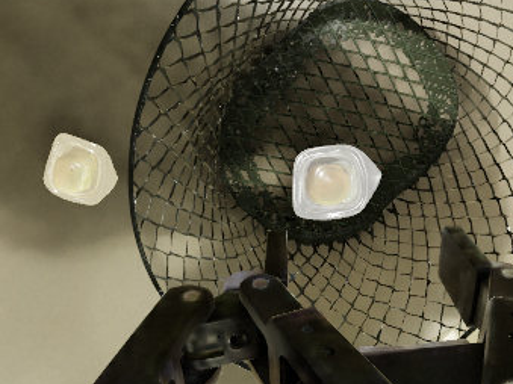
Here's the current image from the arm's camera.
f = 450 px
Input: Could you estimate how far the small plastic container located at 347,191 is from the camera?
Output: Around 23.6 centimetres
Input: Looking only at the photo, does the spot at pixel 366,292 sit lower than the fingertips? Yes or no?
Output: Yes
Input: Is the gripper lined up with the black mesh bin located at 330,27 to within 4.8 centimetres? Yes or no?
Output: No
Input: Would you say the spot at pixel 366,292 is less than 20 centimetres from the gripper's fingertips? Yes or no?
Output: Yes
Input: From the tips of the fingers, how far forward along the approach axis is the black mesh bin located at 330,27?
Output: Around 9.9 centimetres
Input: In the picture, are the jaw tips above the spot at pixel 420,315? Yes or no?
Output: Yes
